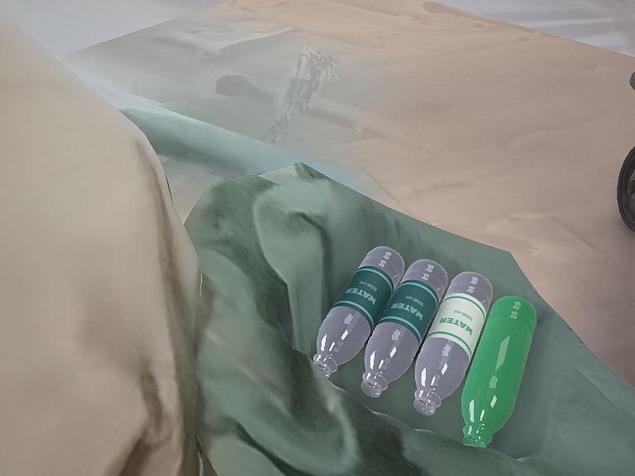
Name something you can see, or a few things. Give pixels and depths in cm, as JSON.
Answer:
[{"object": "green bottle", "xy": [502, 330], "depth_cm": 63.1}, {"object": "clear bottle", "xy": [457, 311], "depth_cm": 64.5}]

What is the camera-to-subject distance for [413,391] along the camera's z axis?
62.4cm

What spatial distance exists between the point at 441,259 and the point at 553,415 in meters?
0.249

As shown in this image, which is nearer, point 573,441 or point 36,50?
point 36,50

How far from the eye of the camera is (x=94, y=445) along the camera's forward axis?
13.64 inches

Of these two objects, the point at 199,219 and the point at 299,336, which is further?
the point at 299,336

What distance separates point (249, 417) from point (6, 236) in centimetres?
22.1

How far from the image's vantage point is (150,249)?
0.431 m

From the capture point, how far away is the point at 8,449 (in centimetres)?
32.0

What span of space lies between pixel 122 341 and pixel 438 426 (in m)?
0.351

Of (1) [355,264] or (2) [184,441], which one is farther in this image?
(1) [355,264]

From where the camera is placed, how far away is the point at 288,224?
0.605m

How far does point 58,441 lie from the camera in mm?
333

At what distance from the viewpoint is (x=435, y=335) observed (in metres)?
0.624

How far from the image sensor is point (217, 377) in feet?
1.477

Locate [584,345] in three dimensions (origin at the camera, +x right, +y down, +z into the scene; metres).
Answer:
(0.296, 0.120, 0.644)

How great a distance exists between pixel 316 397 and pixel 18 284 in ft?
0.908

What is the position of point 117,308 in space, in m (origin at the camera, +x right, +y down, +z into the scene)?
(-0.134, 0.048, 0.391)
